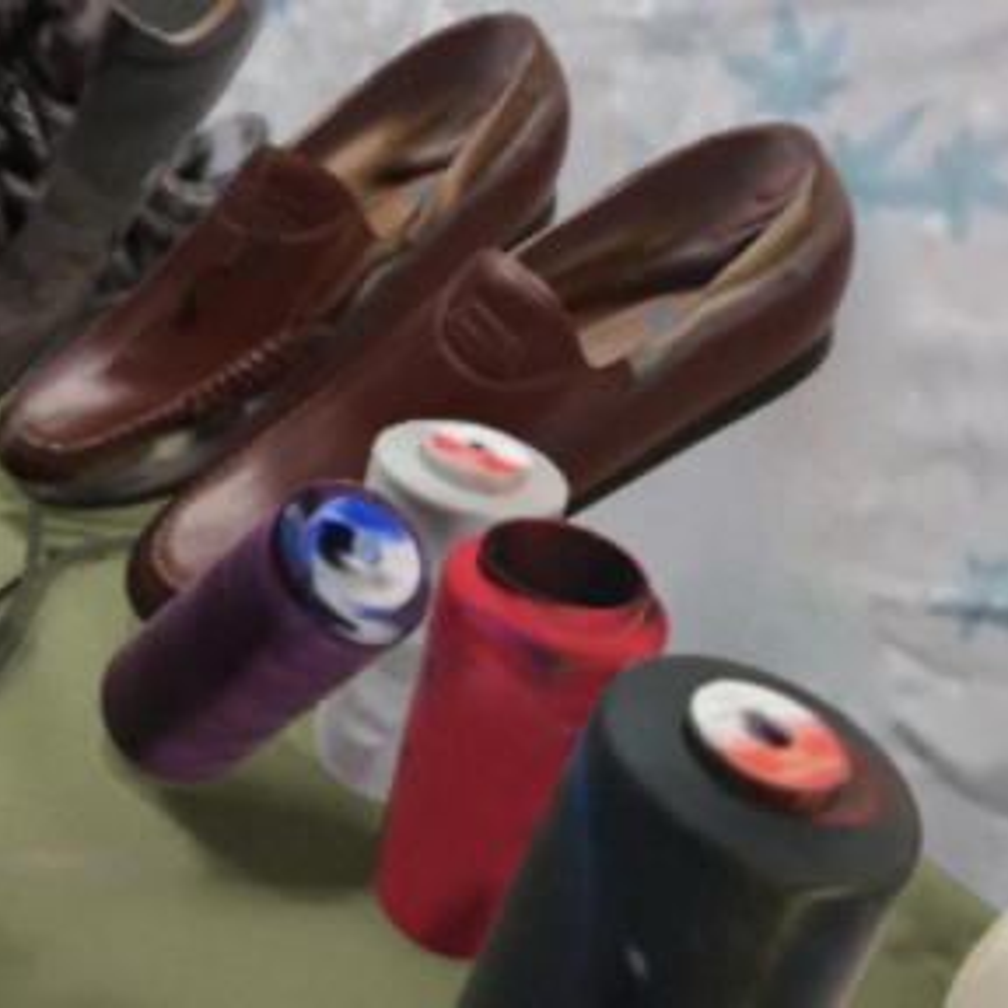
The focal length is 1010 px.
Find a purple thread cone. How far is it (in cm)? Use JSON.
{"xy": [355, 586], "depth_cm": 21.7}
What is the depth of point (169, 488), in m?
0.377
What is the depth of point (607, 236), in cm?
39.4
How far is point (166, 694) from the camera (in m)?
0.250
